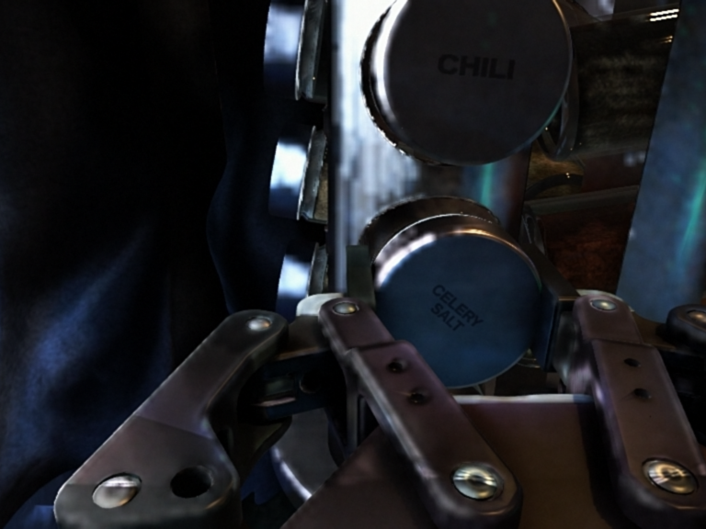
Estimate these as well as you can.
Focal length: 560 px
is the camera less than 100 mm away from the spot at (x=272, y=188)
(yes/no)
No.

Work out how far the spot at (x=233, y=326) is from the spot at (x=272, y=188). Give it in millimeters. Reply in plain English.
roughly 138 mm

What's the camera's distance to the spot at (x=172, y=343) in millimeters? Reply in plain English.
Depth: 275 mm.

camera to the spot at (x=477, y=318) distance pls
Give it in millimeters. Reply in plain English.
Its depth is about 144 mm.

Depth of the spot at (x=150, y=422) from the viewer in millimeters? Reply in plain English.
88 mm, roughly.

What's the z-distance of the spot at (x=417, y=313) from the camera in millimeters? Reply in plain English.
About 143 mm from the camera.

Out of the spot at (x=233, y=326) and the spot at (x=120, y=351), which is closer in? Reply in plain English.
Closer: the spot at (x=233, y=326)

